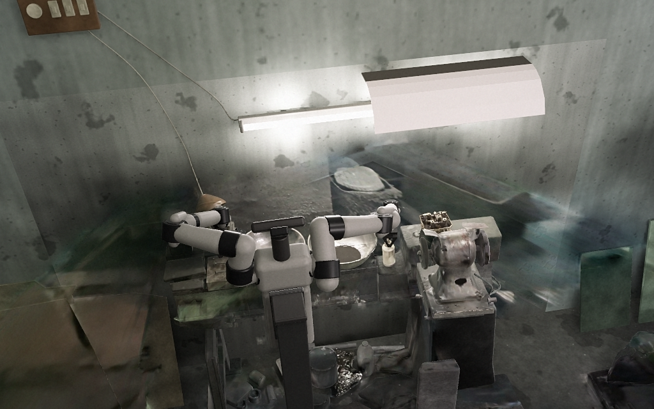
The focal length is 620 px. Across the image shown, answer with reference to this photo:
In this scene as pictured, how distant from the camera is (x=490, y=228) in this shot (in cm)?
277.7

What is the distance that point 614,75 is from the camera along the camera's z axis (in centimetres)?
282.0

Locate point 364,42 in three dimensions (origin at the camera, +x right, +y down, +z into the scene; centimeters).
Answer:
(15.4, -66.7, 254.2)

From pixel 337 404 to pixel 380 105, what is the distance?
63.58 inches

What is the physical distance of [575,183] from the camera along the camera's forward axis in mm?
3147

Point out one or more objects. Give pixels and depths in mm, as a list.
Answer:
- grinding wheel machine (455, 287): 2488 mm
- bottle (366, 362): 3264 mm

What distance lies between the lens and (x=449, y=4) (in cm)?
250.7

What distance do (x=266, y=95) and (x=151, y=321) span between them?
133.7 centimetres

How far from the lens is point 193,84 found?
2529 mm

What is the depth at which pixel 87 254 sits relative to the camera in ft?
9.579

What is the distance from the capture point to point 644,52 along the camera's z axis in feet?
9.110

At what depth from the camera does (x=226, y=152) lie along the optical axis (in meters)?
2.730

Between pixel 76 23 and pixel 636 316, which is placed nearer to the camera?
pixel 76 23

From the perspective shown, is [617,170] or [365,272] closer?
[365,272]

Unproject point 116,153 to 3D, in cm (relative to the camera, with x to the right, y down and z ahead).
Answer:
(-90.3, -22.1, 264.7)

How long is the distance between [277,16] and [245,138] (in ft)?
1.829

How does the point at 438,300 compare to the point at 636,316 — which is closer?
the point at 438,300

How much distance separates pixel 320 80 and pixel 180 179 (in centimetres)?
77.4
